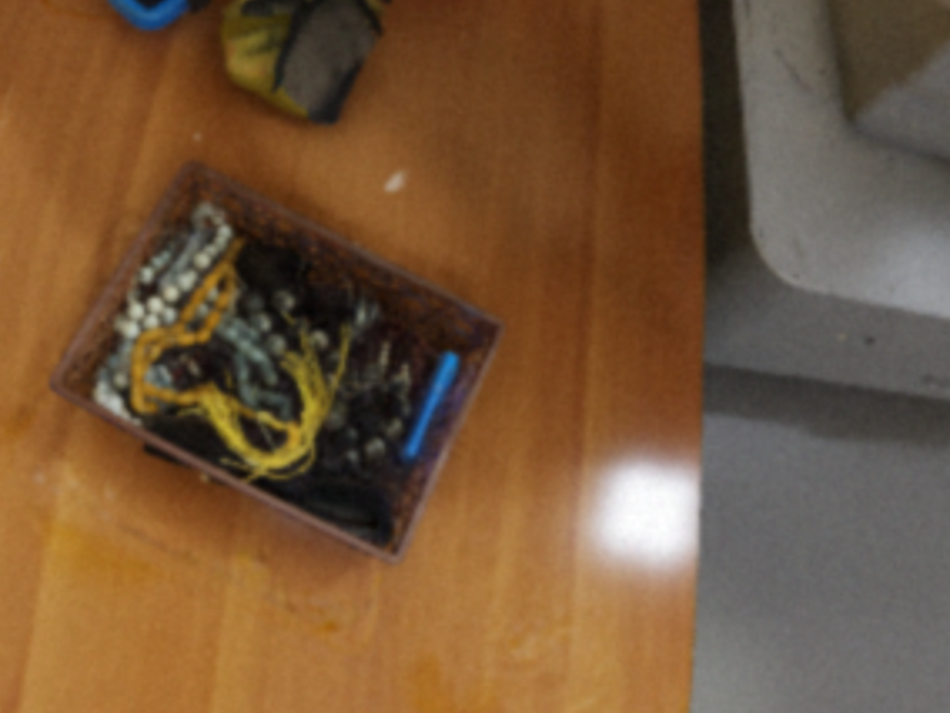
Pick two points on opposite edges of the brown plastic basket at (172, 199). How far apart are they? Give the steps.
Physical span ≈ 21.5 cm
Opposite edges: (113, 271), (451, 447)
Span in pixels = √((451 − 113)² + (447 − 271)²) = 381 px
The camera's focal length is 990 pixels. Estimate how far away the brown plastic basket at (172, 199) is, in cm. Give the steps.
Depth = focal length × physical span ÷ span in pixels = 990 × 21.5 ÷ 381 = 55.9 cm
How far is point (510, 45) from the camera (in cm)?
73.7
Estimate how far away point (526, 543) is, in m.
0.600
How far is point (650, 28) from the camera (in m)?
0.780
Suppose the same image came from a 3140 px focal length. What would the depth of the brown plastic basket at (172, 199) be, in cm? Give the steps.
Depth = focal length × physical span ÷ span in pixels = 3140 × 21.5 ÷ 381 = 177.2 cm
